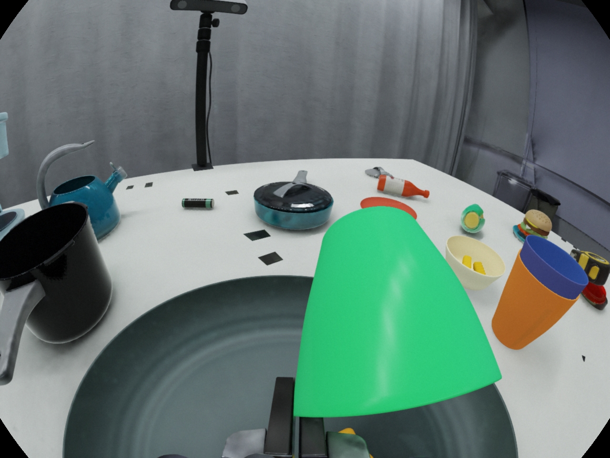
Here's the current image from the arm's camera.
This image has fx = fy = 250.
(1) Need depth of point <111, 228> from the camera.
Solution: 0.269 meters
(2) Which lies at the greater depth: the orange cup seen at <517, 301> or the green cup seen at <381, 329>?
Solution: the orange cup
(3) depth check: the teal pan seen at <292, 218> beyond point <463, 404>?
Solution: yep
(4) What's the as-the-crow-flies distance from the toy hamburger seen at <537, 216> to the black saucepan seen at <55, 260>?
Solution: 0.666 meters
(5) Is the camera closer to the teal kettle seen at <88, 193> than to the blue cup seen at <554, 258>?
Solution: nope
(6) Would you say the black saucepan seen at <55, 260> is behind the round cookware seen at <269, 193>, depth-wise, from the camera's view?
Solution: nope
